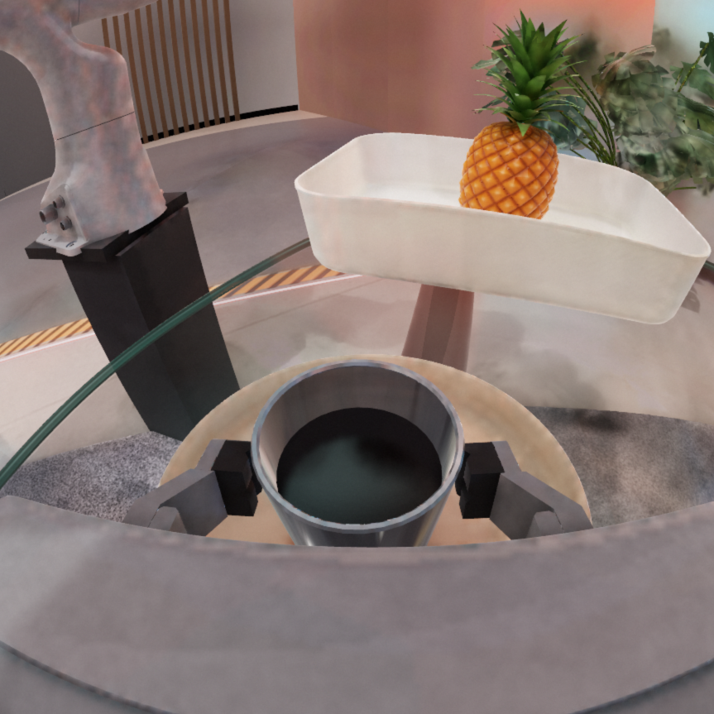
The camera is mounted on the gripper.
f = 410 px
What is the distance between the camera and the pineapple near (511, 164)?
~290 millimetres.
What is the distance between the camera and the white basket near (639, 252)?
~231 millimetres.
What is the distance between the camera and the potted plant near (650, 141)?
~626 millimetres.
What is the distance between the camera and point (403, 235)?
~288 millimetres.
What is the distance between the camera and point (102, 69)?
~306 millimetres.
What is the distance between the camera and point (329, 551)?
~70 millimetres.
